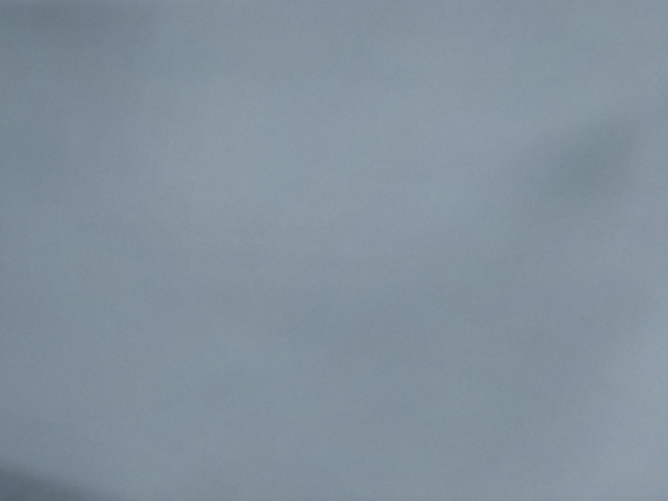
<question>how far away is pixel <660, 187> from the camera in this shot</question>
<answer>0.130 meters.</answer>
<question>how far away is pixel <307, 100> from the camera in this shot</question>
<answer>0.122 meters.</answer>
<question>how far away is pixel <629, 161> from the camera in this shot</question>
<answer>0.127 meters.</answer>
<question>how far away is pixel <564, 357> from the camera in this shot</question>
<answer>0.150 meters.</answer>
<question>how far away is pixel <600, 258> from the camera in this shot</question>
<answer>0.138 meters.</answer>
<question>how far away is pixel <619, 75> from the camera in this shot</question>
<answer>0.120 meters.</answer>
